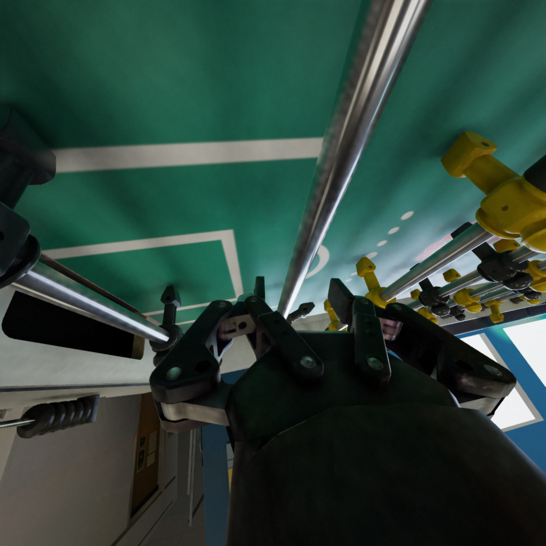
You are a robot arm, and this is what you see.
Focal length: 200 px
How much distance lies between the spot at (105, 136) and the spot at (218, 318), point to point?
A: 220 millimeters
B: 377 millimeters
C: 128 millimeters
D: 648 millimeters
C
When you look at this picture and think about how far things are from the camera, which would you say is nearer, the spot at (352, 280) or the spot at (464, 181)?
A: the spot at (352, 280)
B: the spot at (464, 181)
B
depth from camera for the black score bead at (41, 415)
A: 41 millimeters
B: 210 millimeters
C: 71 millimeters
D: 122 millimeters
B
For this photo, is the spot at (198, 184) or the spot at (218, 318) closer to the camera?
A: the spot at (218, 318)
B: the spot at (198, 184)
A
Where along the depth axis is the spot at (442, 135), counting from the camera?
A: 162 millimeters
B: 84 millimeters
A
